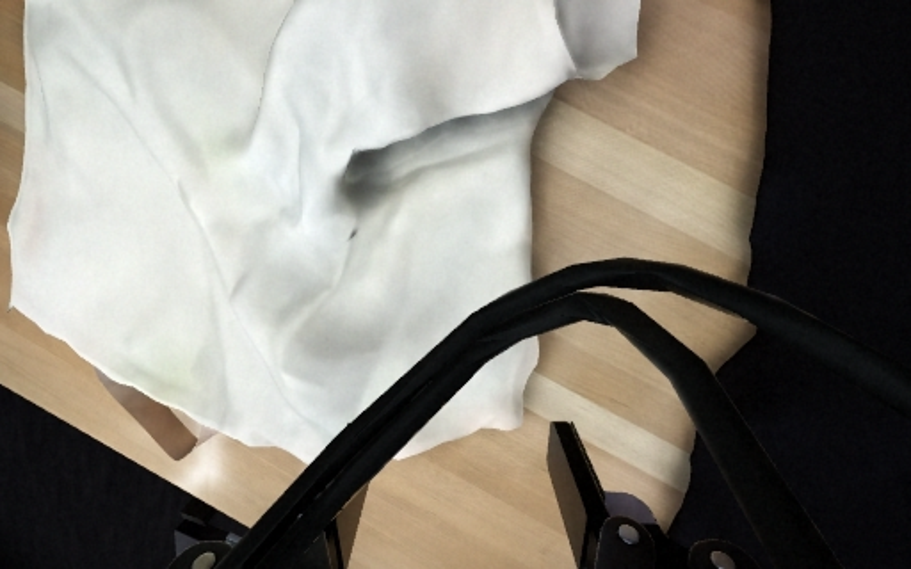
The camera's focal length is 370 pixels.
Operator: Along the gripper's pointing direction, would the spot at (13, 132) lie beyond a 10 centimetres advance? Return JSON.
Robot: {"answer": true}
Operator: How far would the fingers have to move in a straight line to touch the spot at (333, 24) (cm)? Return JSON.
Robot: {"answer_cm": 15.8}
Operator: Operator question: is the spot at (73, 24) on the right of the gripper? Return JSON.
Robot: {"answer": false}
